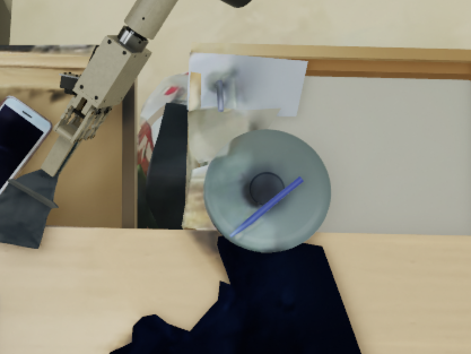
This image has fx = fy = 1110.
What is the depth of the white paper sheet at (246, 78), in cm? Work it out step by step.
True size ≈ 7.7 cm
Opposite edges: (244, 109), (248, 56)
Size in pixels = sqrt((248 - 244)^2 + (109 - 56)^2) = 53 px
Depth = focal length * true size / size in pixels = 1110 * 7.7 / 53 = 161.3 cm
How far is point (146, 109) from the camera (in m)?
2.089
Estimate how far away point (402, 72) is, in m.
1.565
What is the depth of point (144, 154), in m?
2.097
